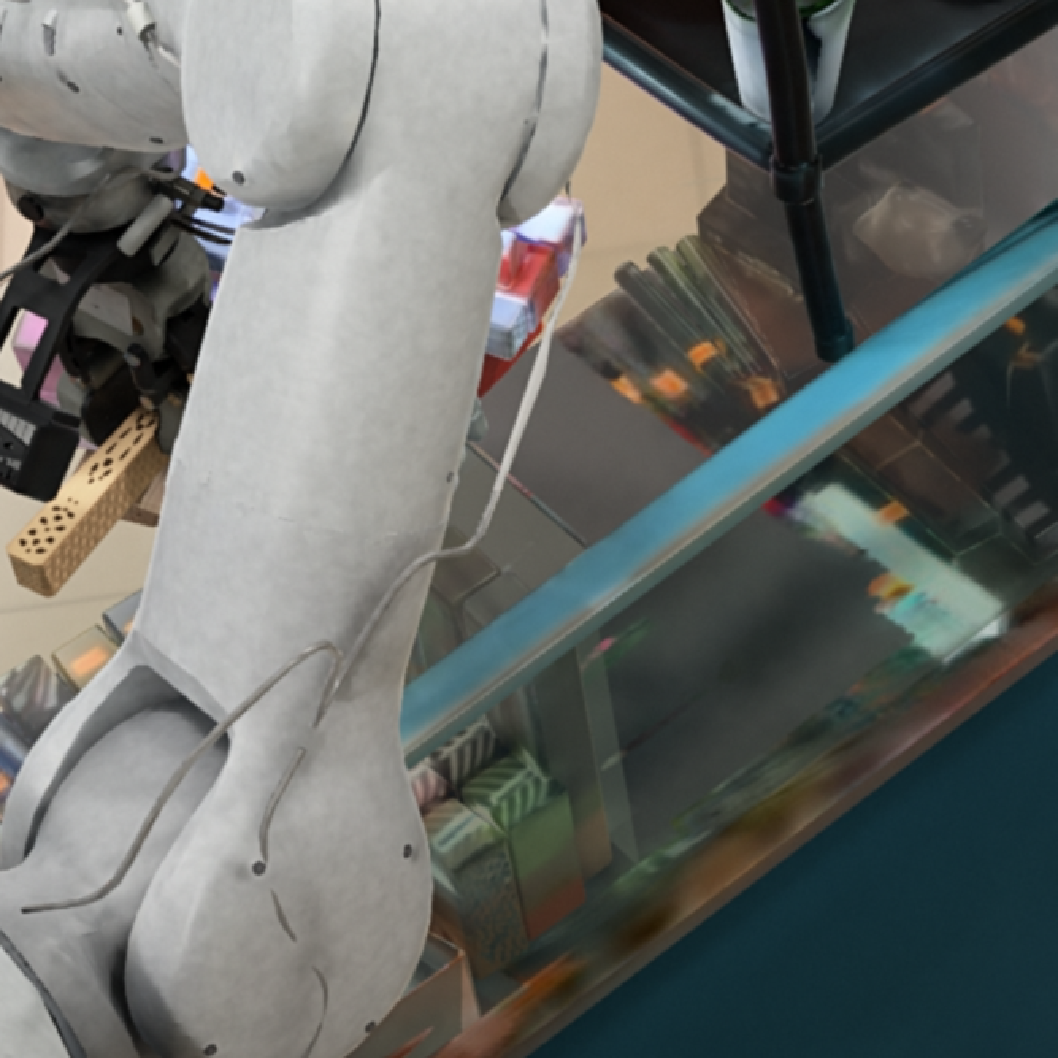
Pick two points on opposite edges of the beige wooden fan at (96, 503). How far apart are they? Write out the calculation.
True size ≈ 2.8 cm
Opposite edges: (69, 480), (117, 521)
Size in pixels = √((117 - 69)² + (521 - 480)²) = 63 px
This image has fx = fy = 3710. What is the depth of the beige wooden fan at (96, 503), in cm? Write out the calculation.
Distance = focal length · true size / size in pixels = 3710 · 2.8 / 63 = 164.9 cm
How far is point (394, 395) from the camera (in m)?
1.165
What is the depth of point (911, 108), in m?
1.709
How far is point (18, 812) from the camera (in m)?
1.266
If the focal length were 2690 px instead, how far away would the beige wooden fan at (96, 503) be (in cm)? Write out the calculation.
Distance = focal length · true size / size in pixels = 2690 · 2.8 / 63 = 119.6 cm
